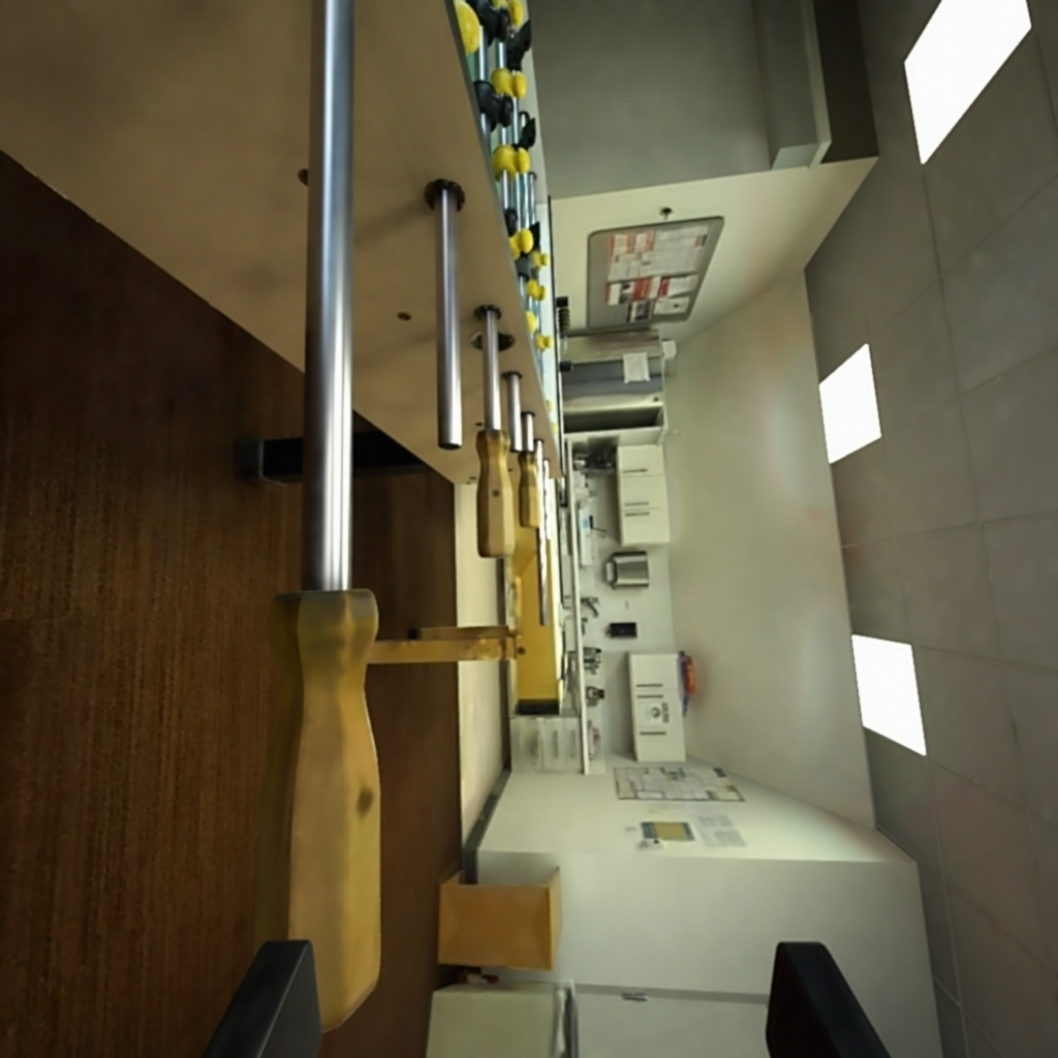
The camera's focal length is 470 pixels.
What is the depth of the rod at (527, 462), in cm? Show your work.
True size ≈ 18.7 cm
Edges: (526, 414), (530, 527)
Apparent size = sqrt((530 - 526)^2 + (527 - 414)^2) = 113 px
Depth = focal length * true size / apparent size = 470 * 18.7 / 113 = 77.8 cm
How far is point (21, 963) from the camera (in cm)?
72.7
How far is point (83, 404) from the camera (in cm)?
86.6
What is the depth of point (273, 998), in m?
0.065
